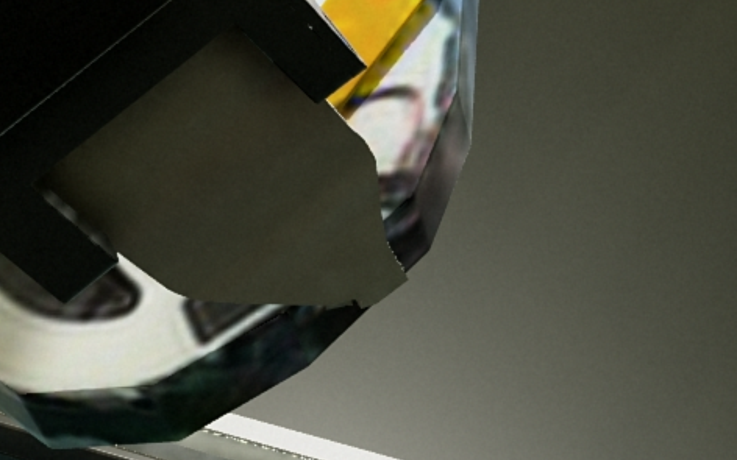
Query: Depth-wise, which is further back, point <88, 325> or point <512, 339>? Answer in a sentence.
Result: Checking point <88, 325> against point <512, 339>, the farther from the camera turns out to be point <512, 339>.
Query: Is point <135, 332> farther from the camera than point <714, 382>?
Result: Nope.
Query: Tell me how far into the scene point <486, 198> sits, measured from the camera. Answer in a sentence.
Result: The camera sees point <486, 198> at a depth of 16.9 inches.
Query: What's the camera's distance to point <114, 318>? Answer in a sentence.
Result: The estimated depth of point <114, 318> from the camera is 12.3 inches.
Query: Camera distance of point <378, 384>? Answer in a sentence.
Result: The camera is separated from point <378, 384> by 15.6 inches.
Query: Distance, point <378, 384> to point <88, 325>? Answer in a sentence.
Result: distance from point <378, 384> to point <88, 325> is roughly 3.6 inches
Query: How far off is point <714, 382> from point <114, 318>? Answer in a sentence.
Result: The actual distance between point <114, 318> and point <714, 382> is close to 4.6 inches.
